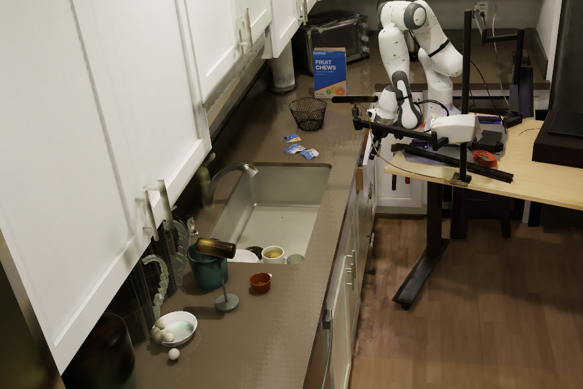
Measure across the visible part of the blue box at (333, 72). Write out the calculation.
Actual span ≈ 17.1 cm
Opposite edges: (313, 73), (346, 72)
Span in pixels = √((346 − 313)² + (73 − 72)²) = 33 px
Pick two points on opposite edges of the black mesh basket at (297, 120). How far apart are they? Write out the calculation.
Actual span ≈ 15.6 cm
Opposite edges: (295, 120), (325, 112)
Span in pixels = √((325 − 295)² + (120 − 112)²) = 31 px
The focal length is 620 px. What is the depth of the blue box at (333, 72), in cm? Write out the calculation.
Depth = focal length × actual span ÷ span in pixels = 620 × 17.1 ÷ 33 = 321.3 cm
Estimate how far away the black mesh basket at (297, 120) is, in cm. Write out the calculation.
Depth = focal length × actual span ÷ span in pixels = 620 × 15.6 ÷ 31 = 312.0 cm
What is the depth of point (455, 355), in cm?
290.0
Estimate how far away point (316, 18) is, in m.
3.62
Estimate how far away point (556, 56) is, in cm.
333.0
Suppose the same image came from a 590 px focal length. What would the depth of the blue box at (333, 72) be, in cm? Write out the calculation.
Depth = focal length × actual span ÷ span in pixels = 590 × 17.1 ÷ 33 = 305.7 cm
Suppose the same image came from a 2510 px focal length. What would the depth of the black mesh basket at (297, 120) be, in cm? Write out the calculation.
Depth = focal length × actual span ÷ span in pixels = 2510 × 15.6 ÷ 31 = 1263.1 cm
